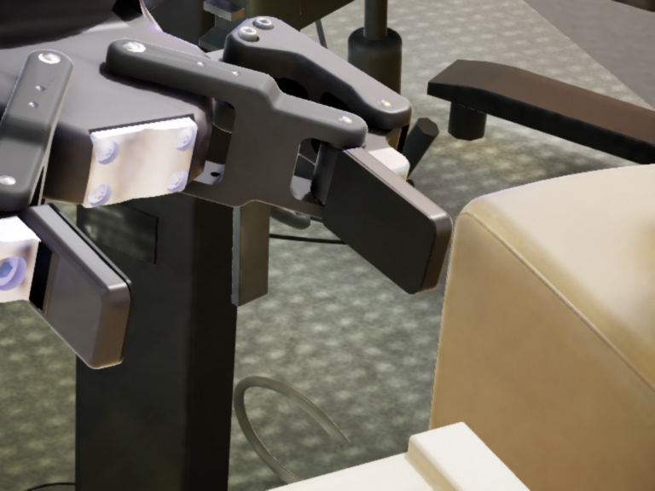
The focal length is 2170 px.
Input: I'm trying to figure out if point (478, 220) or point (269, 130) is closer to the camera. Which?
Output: Point (269, 130).
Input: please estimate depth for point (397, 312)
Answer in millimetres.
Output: 2005 millimetres.
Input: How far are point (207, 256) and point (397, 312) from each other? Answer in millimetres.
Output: 834 millimetres.
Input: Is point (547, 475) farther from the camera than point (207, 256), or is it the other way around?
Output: Point (207, 256).
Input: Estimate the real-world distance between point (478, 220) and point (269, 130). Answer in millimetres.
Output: 245 millimetres.
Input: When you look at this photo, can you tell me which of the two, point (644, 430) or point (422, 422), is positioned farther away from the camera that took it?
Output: Point (422, 422).
